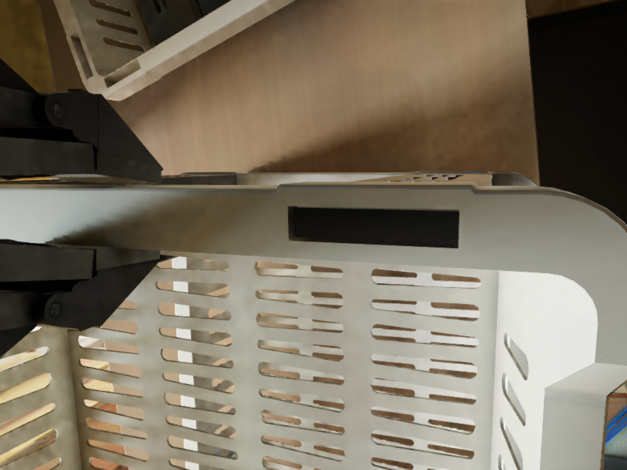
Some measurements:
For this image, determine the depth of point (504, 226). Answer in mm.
~95 millimetres
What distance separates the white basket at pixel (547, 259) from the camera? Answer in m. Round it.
~0.09 metres
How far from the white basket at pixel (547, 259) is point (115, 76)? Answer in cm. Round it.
~42 centimetres
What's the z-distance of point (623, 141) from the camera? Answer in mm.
~761 millimetres
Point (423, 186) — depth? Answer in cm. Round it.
~10 centimetres
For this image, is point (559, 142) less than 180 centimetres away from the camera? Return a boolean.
True
